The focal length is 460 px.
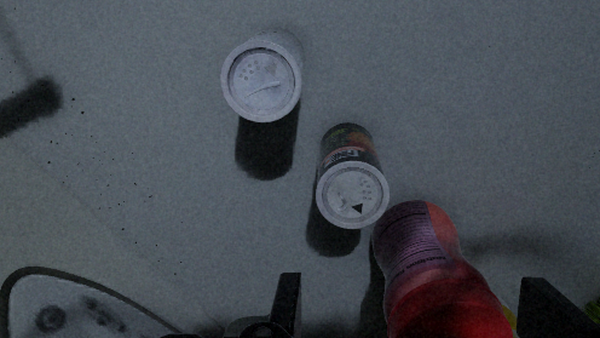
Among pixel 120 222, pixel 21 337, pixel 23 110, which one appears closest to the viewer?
pixel 21 337

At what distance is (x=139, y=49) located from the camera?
0.32m

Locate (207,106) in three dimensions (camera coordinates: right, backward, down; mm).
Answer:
(-67, -335, -45)

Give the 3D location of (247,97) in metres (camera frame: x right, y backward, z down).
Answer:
(-0.028, -0.243, -0.037)

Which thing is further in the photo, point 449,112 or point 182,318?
point 182,318

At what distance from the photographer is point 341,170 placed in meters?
0.26

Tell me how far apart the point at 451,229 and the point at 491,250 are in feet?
0.22

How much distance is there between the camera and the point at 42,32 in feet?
1.05

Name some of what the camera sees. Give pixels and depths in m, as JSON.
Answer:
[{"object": "pepper shaker", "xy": [361, 202], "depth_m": 0.263}, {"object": "cylindrical container", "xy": [269, 80], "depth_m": 0.239}]

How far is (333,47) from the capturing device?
1.037ft

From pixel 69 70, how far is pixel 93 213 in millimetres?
112

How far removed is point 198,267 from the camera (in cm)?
38.6

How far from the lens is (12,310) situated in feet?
1.02

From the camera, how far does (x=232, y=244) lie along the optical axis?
1.236 feet

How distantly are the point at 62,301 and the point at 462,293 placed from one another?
0.28 m

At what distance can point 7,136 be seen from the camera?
34.9 cm

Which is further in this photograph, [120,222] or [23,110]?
[120,222]

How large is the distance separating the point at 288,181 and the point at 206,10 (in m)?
0.13
